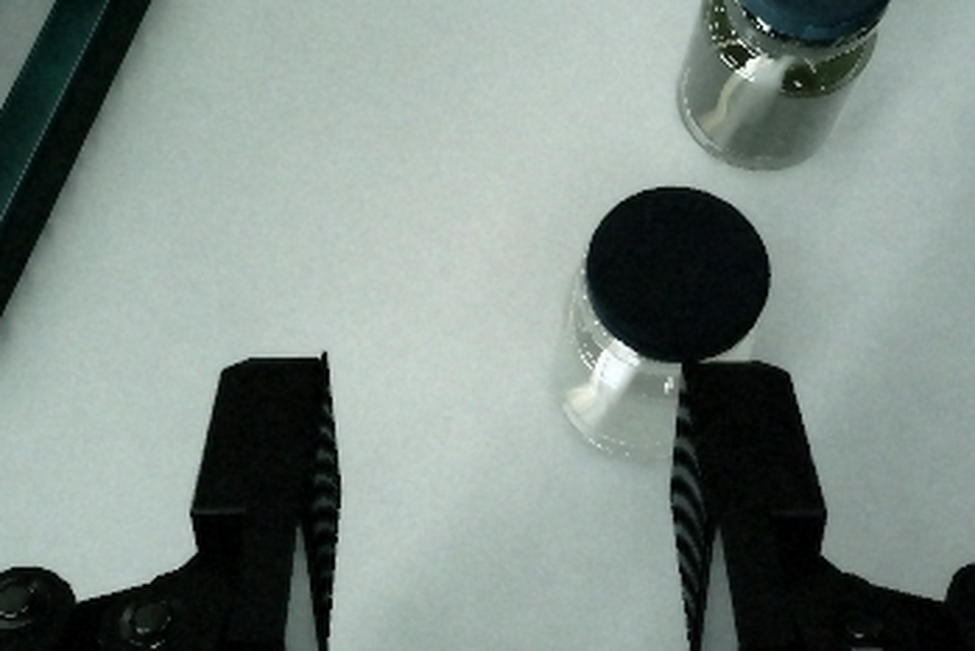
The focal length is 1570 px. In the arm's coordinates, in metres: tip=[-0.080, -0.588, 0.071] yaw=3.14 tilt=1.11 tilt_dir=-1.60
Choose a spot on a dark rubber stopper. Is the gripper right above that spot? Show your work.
Dark rubber stopper: at (685, 252)
Where the gripper would land: (479, 550)
Offset right in the image ≈ 0.020 m
Offset up in the image ≈ 0.023 m
Image right, in the arm's axes = (cos(yaw), sin(yaw)) = (cos(3.14), sin(3.14)) = (-1.000, 0.002)
Image up, in the arm's axes = (-sin(yaw), cos(yaw)) = (-0.002, -1.000)
Move = offset right × image right + offset up × image up = 0.020 × (-1.000, 0.002) + 0.023 × (-0.002, -1.000) = (-0.020, -0.023) m
Goal = tip + move = (-0.080, -0.588) + (-0.020, -0.023) = (-0.100, -0.611) m
Length of the move = √((-0.020)² + (-0.023)²) = 0.030 m
Lined up (within 0.02 m)? 0.030 ≥ 0.02, so no
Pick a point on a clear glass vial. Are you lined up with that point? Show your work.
Clear glass vial: at (741, 115)
Where the gripper would land: (479, 550)
Offset right in the image ≈ 0.031 m
Offset up in the image ≈ 0.051 m
Image right, in the arm's axes = (cos(yaw), sin(yaw)) = (cos(3.14), sin(3.14)) = (-1.000, 0.002)
Image up, in the arm's axes = (-sin(yaw), cos(yaw)) = (-0.002, -1.000)
Move = offset right × image right + offset up × image up = 0.031 × (-1.000, 0.002) + 0.051 × (-0.002, -1.000) = (-0.031, -0.051) m
Goal = tip + move = (-0.080, -0.588) + (-0.031, -0.051) = (-0.111, -0.639) m
Length of the move = √((-0.031)² + (-0.051)²) = 0.060 m
Lined up (within 0.02 m)? 0.060 ≥ 0.02, so no
